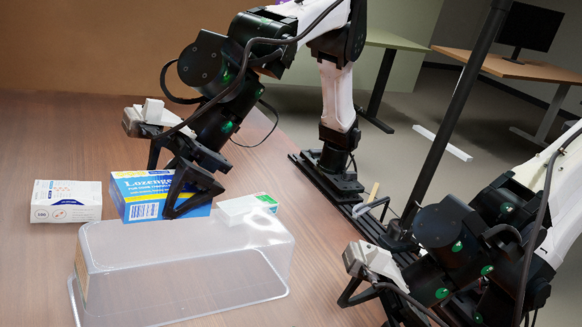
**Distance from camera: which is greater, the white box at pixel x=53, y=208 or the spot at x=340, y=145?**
Farther: the spot at x=340, y=145

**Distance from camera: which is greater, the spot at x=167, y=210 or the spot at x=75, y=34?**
Farther: the spot at x=75, y=34

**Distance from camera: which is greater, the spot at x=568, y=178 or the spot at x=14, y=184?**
Farther: the spot at x=14, y=184

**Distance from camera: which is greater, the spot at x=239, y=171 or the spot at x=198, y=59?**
Farther: the spot at x=239, y=171

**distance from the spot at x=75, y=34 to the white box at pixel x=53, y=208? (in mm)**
Looks like 650 mm.

